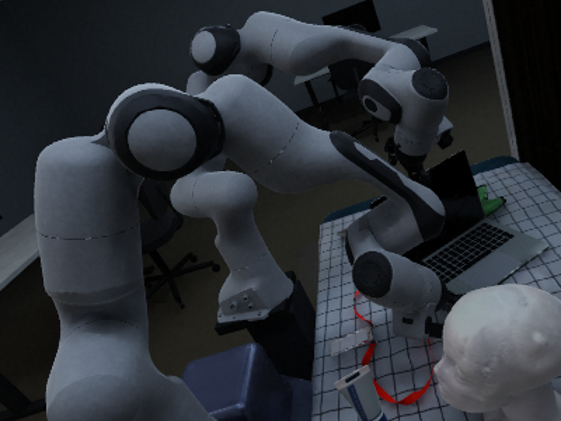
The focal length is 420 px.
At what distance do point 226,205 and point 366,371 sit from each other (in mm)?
504

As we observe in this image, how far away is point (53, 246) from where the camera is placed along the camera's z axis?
54.3 centimetres

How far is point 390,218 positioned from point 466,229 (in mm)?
509

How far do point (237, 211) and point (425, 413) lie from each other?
57.1 cm

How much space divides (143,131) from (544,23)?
1.289m

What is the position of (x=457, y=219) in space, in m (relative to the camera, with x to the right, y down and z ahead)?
(0.476, 0.023, 1.049)

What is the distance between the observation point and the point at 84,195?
1.730 ft

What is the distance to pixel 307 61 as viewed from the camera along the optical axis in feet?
2.935

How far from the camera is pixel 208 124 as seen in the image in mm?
503

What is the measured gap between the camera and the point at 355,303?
3.409 feet

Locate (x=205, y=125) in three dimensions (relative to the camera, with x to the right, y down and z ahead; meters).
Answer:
(-0.079, -0.097, 0.499)

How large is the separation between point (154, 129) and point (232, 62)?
542 mm

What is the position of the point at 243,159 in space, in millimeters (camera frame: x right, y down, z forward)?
(-44, -70, 585)

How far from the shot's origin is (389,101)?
0.769 metres

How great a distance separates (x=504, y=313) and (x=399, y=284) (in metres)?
0.164

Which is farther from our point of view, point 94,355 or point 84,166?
point 94,355

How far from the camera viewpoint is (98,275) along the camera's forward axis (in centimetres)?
55.6

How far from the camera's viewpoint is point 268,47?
2.999 feet

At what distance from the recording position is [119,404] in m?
0.539
